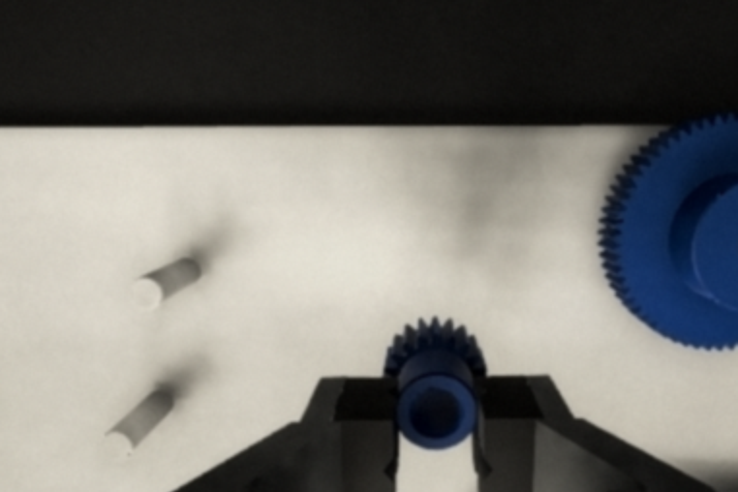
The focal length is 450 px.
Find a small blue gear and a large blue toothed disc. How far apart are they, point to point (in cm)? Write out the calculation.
Small blue gear: pixel (432, 403), depth ≈ 9.5 cm
Large blue toothed disc: pixel (692, 245), depth ≈ 10.7 cm
Offset across the image ≈ 6.9 cm
Depth offset = 10.7 - 9.5 = 1.2 cm
Distance = √(offset across the image² + depth offset²) = √(6.9² + 1.2²) = 7.0 cm
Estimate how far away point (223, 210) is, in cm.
12.0
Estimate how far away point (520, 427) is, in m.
0.072
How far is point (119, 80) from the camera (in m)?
0.120
